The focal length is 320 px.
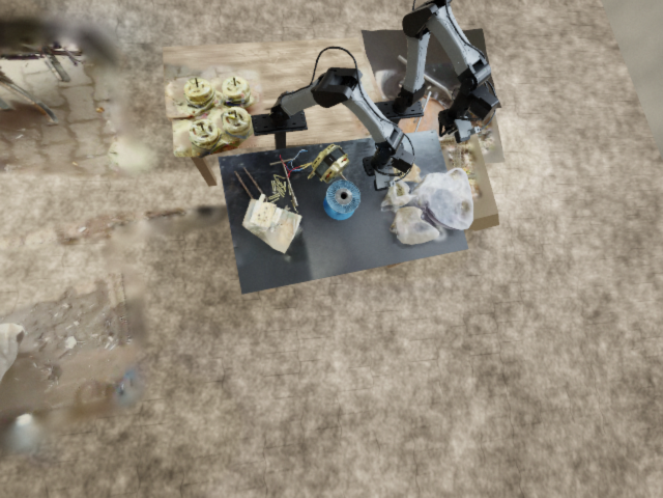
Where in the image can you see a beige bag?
(409, 230)

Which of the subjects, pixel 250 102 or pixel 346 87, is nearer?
pixel 346 87

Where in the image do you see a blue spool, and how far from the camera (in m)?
[341, 195], 1.157 m

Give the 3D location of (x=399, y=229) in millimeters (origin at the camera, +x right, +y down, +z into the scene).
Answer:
(258, -73, 1208)

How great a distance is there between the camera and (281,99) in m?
1.09

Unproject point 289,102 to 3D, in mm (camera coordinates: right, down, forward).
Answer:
(-139, -485, 1053)

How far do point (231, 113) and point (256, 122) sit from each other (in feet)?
0.82

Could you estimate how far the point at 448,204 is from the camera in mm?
1216

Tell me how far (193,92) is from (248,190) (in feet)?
1.91

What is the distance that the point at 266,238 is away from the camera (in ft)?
3.61

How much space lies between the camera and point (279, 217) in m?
1.09

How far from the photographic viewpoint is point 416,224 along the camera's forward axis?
120.9 cm

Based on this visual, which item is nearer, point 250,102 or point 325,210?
point 325,210

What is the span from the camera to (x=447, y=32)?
3.024ft

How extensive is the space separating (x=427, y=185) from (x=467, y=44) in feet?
1.50

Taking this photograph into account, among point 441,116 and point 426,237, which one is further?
point 426,237

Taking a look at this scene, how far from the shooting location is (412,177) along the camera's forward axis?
1.27m

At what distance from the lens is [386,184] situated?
3.828 ft

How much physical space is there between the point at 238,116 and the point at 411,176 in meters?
0.79

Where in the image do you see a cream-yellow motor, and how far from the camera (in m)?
(202, 99), 1.385 m

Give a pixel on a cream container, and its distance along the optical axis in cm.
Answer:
(268, 227), 110.2 cm
